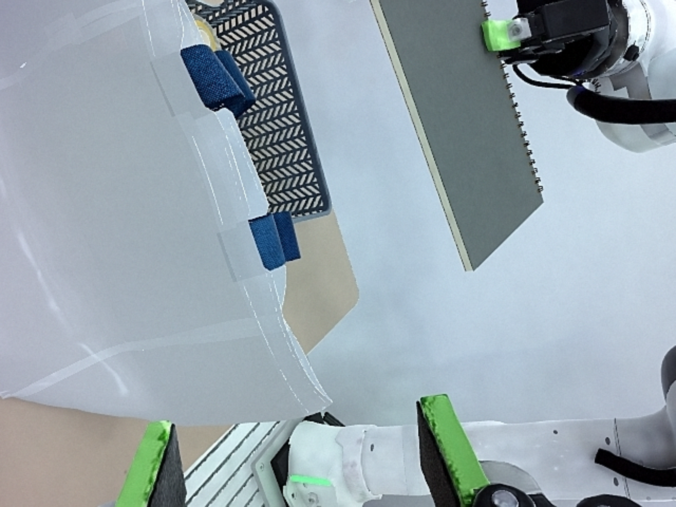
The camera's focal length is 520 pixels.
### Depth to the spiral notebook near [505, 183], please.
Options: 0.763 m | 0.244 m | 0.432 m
0.432 m

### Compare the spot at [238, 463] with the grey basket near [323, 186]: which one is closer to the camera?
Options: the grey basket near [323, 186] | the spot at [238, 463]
the grey basket near [323, 186]

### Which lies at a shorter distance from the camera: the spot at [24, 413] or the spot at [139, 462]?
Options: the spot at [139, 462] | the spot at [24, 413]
the spot at [139, 462]

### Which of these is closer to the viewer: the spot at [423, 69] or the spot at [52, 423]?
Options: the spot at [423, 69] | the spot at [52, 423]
the spot at [423, 69]

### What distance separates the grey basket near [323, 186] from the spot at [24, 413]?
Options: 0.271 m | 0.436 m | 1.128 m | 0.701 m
0.436 m

